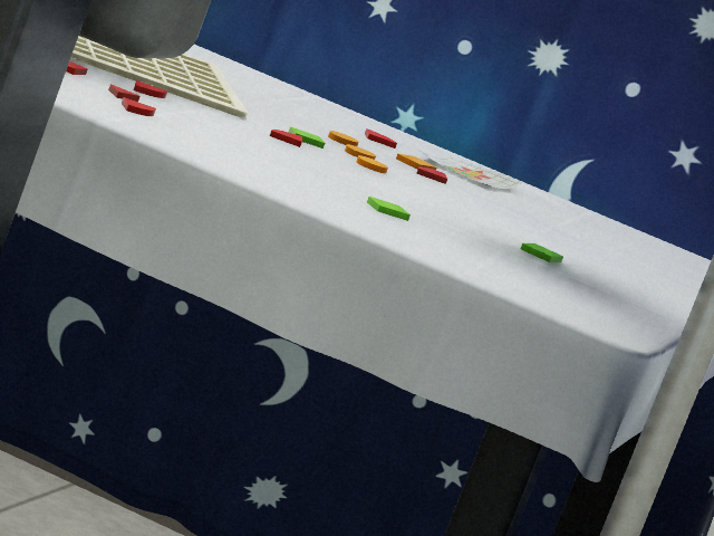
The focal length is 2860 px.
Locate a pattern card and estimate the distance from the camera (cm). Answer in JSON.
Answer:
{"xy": [473, 172], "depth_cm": 242.7}

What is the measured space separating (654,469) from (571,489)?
75.3 cm

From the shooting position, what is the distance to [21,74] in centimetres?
171.2

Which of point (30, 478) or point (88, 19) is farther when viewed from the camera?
point (30, 478)

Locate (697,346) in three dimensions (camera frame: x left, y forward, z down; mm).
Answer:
(-199, 1670, 46)

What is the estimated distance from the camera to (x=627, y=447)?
7.927 feet

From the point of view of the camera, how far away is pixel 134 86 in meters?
2.177

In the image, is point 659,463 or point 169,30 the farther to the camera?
point 169,30

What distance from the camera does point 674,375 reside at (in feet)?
5.499

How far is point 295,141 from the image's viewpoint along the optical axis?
2.204m

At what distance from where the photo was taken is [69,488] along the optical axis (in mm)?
3798

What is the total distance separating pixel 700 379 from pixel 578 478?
762 mm

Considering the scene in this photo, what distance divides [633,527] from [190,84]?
0.736 m

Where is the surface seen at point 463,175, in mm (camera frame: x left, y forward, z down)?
(-89, 2381, -77)

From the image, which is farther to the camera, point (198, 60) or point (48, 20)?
point (198, 60)

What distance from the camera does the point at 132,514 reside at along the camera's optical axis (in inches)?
149.24

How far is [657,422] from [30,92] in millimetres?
427

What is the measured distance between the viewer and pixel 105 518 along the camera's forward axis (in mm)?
3727
